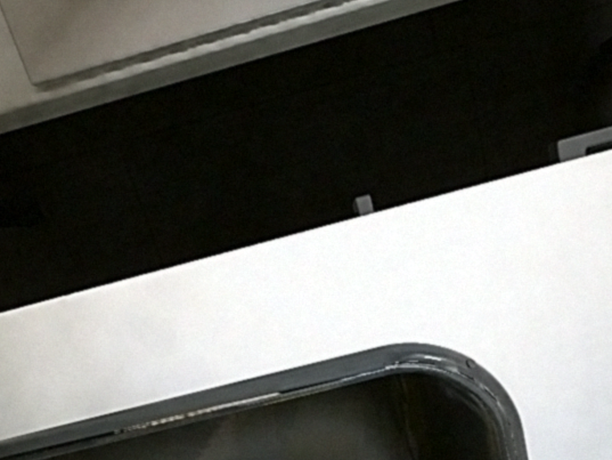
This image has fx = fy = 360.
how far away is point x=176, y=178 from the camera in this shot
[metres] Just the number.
0.693
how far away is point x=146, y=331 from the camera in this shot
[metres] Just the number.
0.113
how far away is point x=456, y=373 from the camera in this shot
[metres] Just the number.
0.097
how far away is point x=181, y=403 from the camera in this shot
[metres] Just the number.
0.108
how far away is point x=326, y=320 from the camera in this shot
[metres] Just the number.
0.107
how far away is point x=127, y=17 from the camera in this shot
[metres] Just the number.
0.234
